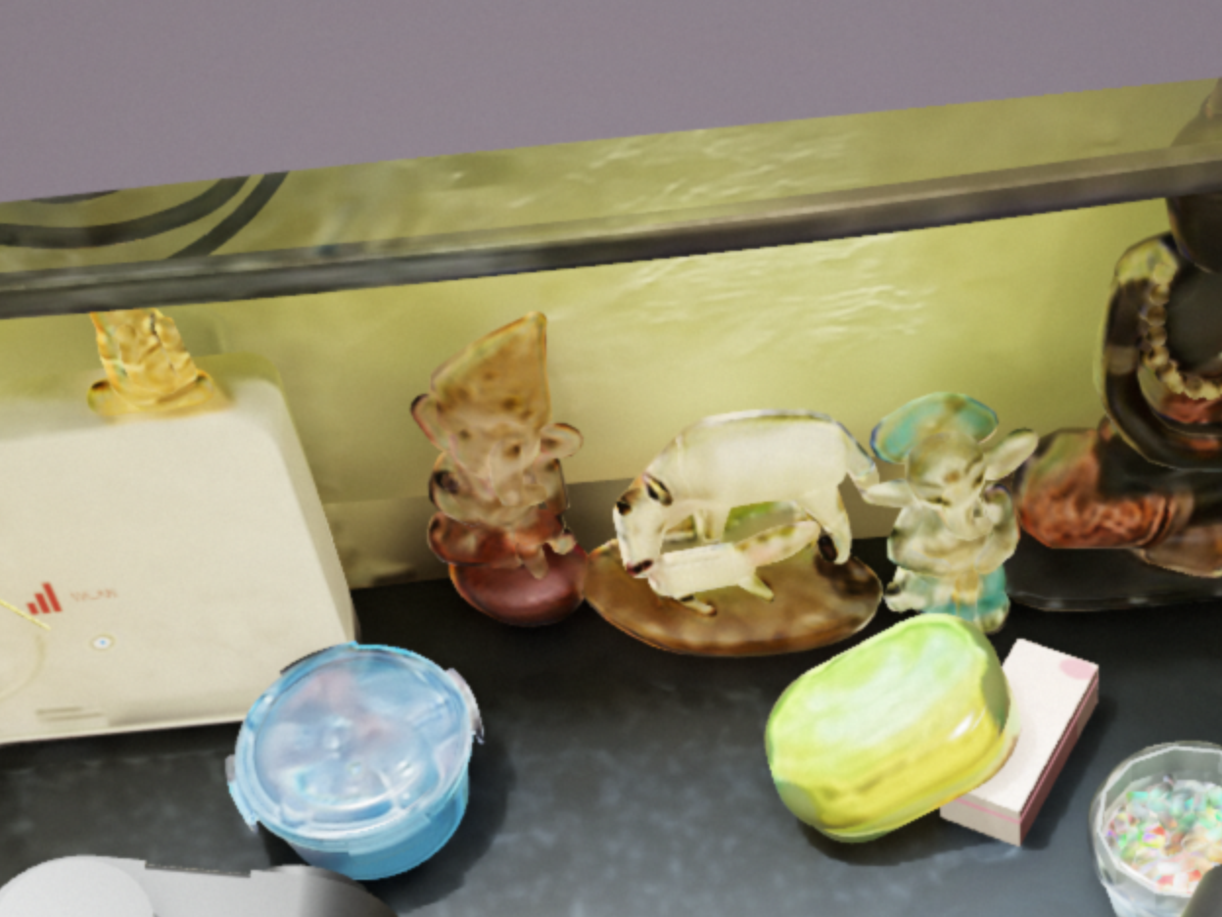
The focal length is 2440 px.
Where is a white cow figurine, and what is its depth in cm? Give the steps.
Location: (719, 522)
Edges: (732, 411), (732, 655)
Size in pixels = 655 - 411 = 244 px
True size ≈ 10.8 cm
Depth = focal length × true size / size in pixels = 2440 × 10.8 / 244 = 108.0 cm
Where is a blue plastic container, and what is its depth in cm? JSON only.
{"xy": [343, 706], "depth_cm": 102.1}
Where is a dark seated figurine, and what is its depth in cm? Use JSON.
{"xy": [1217, 292], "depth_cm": 94.2}
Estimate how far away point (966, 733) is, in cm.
96.0
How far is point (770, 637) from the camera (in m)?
1.052
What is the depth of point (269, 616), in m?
1.034
